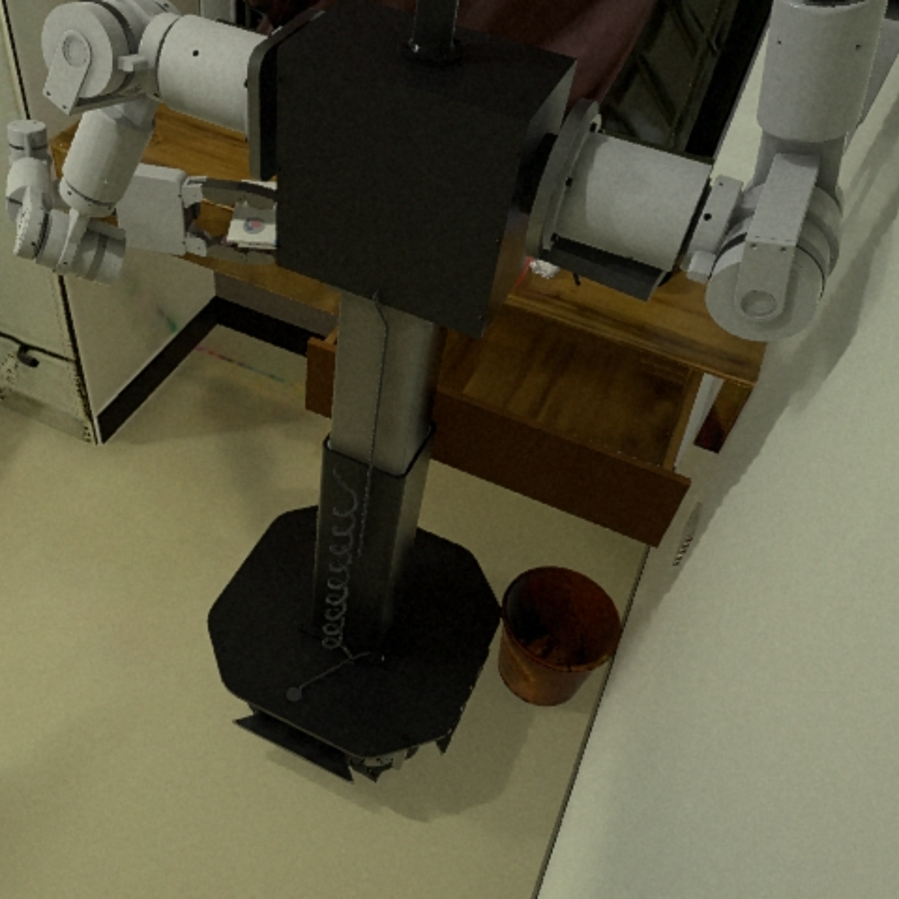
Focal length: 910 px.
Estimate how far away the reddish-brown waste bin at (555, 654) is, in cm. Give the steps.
Real size ≈ 29.4 cm
Opposite edges: (502, 678), (597, 583)
Apparent size = √((597 - 502)² + (678 - 583)²) = 134 px
Distance from the camera = focal length × real size / apparent size = 910 × 29.4 / 134 = 199.7 cm
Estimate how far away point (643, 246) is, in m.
0.959
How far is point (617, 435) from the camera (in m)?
1.520
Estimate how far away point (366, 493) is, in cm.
138.7
